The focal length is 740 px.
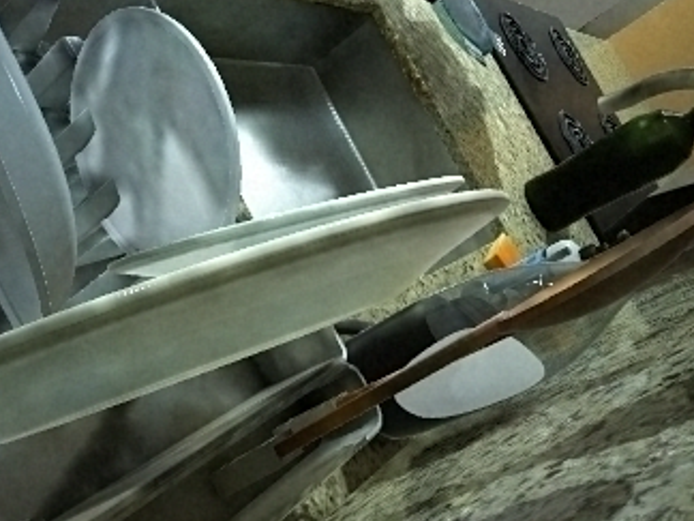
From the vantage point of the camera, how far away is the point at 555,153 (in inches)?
55.32

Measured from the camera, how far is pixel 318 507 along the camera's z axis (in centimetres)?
53.7

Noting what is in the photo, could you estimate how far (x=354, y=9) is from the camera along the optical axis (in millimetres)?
1062

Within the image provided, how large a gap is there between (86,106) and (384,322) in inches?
10.96

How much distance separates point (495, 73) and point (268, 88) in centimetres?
52.3

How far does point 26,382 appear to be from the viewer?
0.182 metres

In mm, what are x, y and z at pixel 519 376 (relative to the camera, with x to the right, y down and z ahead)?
(125, 84, 542)

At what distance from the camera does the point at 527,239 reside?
111.2 centimetres

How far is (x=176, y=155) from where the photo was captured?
349 millimetres

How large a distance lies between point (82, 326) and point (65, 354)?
16mm

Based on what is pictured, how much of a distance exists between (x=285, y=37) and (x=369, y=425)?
2.278ft

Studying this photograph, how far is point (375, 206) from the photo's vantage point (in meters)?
0.329

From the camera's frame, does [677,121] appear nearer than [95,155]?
No

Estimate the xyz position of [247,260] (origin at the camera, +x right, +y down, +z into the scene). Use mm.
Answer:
(-22, 0, 167)

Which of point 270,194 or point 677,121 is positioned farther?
point 677,121

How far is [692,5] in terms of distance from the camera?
2.546 m

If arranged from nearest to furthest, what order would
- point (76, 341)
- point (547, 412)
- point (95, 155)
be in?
point (76, 341) < point (95, 155) < point (547, 412)
